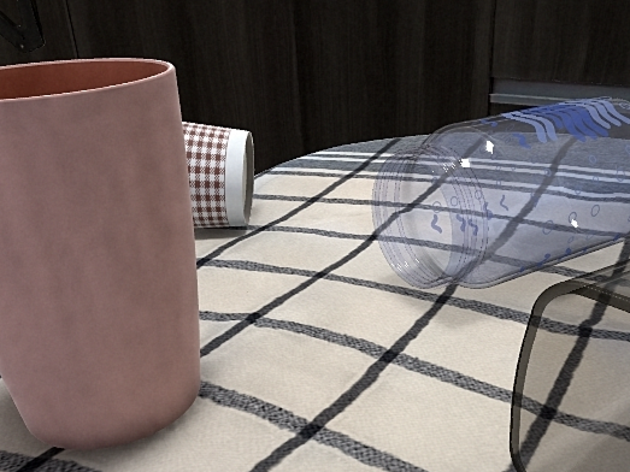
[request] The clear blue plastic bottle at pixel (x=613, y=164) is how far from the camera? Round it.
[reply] 27 centimetres
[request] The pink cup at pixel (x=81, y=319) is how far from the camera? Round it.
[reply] 18 centimetres
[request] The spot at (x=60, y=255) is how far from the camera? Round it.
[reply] 17 centimetres
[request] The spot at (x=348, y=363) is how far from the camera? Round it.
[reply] 24 centimetres
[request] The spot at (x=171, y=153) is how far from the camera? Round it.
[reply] 18 centimetres
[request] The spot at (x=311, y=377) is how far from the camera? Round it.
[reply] 23 centimetres
